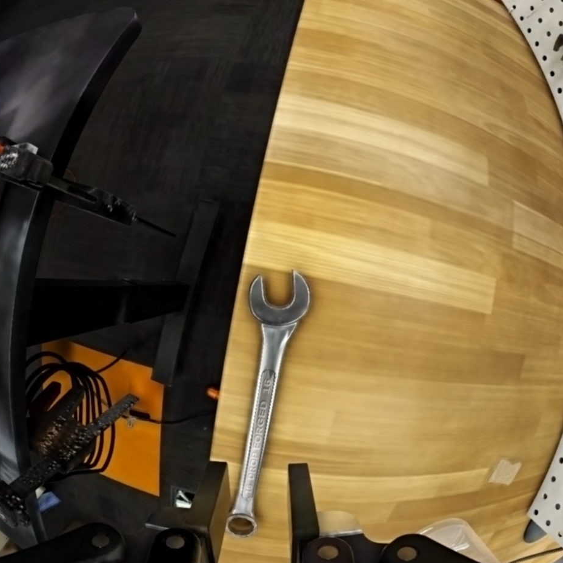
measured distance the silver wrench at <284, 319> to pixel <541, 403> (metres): 0.260
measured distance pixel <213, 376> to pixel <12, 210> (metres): 0.854
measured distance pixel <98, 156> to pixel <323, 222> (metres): 1.139
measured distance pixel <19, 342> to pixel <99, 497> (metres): 1.407
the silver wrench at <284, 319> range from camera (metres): 0.162
